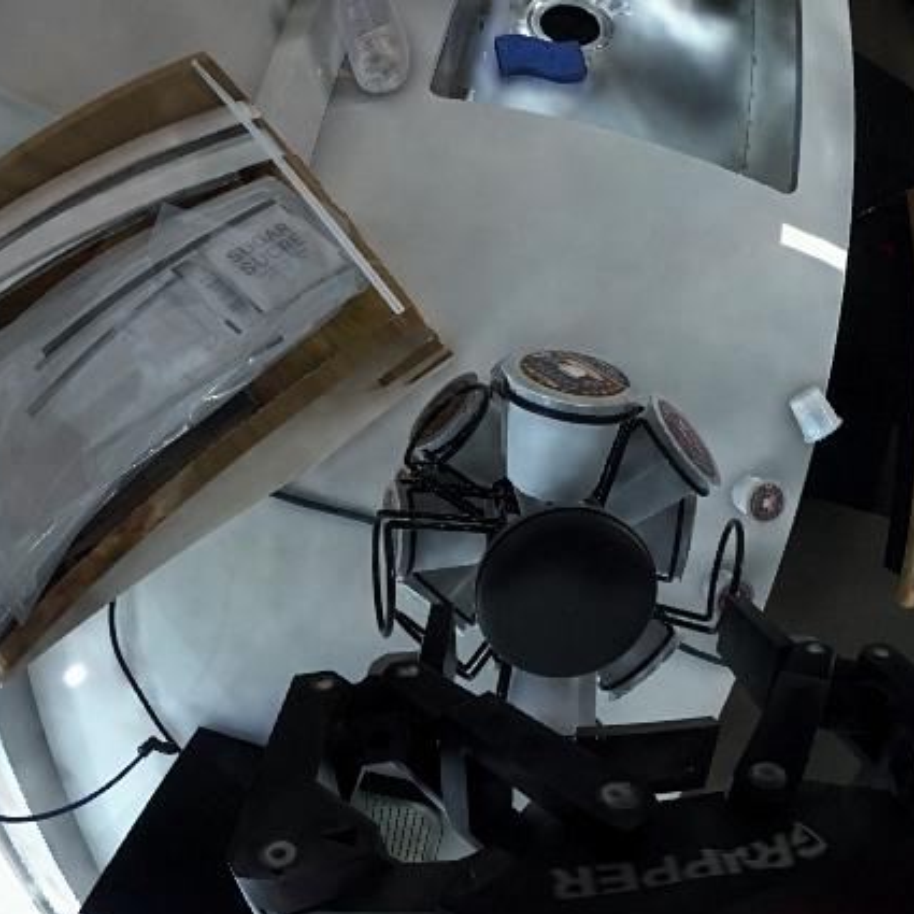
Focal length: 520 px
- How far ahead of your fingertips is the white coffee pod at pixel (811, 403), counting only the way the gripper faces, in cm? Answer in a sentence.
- The fingertips would draw level with the white coffee pod at pixel (811, 403) after a forward move of 31.7 cm.
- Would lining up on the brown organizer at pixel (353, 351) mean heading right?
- No.
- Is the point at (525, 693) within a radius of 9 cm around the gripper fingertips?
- Yes.
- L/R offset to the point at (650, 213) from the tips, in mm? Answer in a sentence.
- Compared with the fingertips, the point at (650, 213) sits off to the side by 127 mm right.
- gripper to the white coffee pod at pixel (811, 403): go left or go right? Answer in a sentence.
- To center on the white coffee pod at pixel (811, 403), the arm must translate right.
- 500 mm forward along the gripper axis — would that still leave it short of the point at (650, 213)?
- No.
